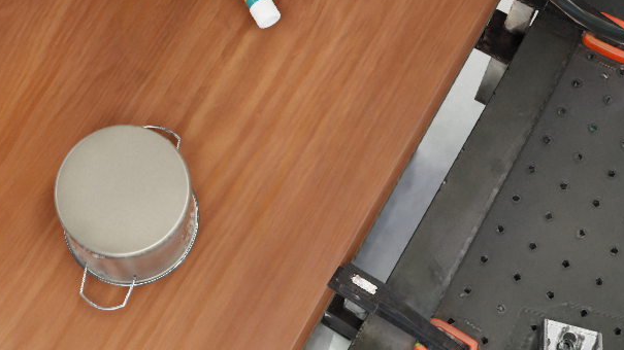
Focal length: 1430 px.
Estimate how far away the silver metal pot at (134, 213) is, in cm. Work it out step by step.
Physical size ~ 11.5 cm
Edges: (105, 127), (147, 284)
Size in pixels = sqrt((147 - 105)**2 + (284 - 127)**2) = 163 px
Distance from the camera = focal length * physical size / size in pixels = 1430 * 11.5 / 163 = 100.9 cm
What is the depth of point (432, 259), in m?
1.011
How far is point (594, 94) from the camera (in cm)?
104.8
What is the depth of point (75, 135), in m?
1.027
